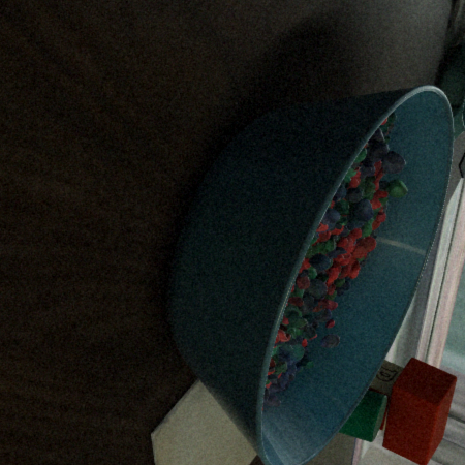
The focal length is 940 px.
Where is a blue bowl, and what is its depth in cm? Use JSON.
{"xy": [242, 227], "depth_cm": 35.0}
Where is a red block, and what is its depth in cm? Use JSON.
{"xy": [413, 402], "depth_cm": 55.0}
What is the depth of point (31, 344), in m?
0.327
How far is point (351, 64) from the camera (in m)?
0.475
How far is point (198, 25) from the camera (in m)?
0.340
